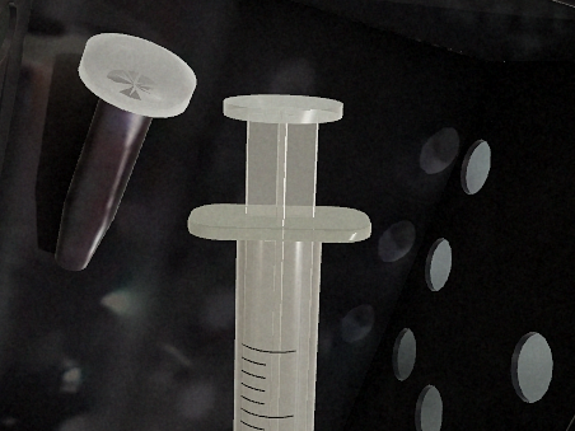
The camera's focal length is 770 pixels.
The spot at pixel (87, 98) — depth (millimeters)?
~177 millimeters
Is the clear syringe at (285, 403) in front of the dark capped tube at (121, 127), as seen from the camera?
yes
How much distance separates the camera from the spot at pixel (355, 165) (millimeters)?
~184 millimeters
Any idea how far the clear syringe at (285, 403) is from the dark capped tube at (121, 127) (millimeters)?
~87 millimeters
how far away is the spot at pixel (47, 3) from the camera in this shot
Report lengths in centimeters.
~16.7 centimeters
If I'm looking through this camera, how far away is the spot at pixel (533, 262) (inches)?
~5.8 inches
